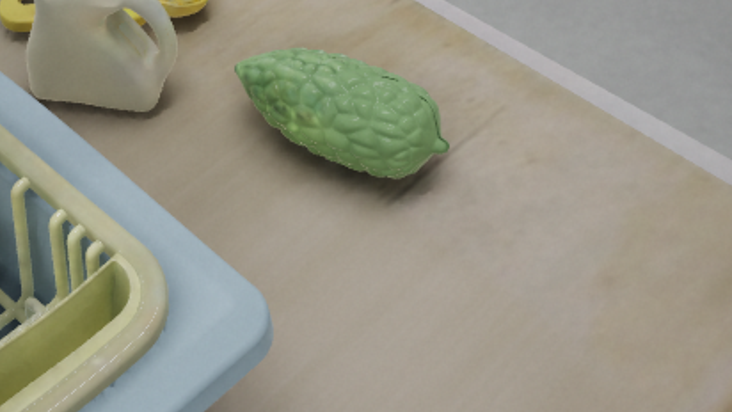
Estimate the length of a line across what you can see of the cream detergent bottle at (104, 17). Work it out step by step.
Physical span ≈ 5.6 cm
Edge pixels: (35, 14), (171, 21)
Apparent span = sqrt((171 - 35)^2 + (21 - 14)^2) = 136 px
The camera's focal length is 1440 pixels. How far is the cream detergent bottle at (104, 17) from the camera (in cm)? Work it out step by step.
Depth = focal length * physical span / apparent span = 1440 * 5.6 / 136 = 59.3 cm
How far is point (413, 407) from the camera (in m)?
0.52
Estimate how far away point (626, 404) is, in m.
0.52
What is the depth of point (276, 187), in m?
0.59
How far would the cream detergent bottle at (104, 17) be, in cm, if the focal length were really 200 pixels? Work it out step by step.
Depth = focal length * physical span / apparent span = 200 * 5.6 / 136 = 8.2 cm
